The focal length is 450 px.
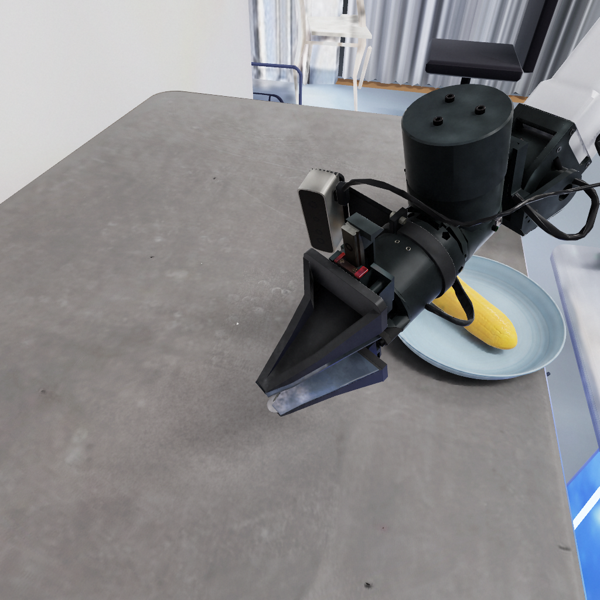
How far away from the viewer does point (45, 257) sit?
0.60 meters

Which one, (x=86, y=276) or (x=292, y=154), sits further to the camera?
(x=292, y=154)

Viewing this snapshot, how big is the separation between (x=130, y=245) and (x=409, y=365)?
0.41 meters

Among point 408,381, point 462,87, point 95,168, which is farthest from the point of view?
point 95,168

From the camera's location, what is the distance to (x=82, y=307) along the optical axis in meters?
0.53

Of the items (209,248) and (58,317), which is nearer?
(58,317)

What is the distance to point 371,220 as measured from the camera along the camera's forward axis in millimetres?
323

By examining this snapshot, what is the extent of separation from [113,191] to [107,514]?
20.47 inches

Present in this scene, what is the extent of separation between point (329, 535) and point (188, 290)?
32.4 cm

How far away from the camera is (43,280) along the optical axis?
1.858ft

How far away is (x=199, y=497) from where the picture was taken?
14.73 inches

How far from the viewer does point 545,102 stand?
1.023 ft

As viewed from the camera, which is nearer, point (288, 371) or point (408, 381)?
point (288, 371)

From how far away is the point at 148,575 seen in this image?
33.2 cm

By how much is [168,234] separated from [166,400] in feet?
0.93

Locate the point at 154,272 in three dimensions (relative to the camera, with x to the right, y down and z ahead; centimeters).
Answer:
(-18.7, -3.5, 58.2)

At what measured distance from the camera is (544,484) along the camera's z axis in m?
0.39

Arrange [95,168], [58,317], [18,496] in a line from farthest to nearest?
1. [95,168]
2. [58,317]
3. [18,496]

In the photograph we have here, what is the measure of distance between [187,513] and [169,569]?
41mm

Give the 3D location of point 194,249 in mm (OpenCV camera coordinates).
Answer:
(-144, -69, 619)

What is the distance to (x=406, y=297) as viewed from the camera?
0.28 meters

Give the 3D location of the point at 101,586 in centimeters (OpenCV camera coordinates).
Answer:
(-14.3, 20.7, 32.7)

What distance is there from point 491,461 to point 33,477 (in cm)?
39.6
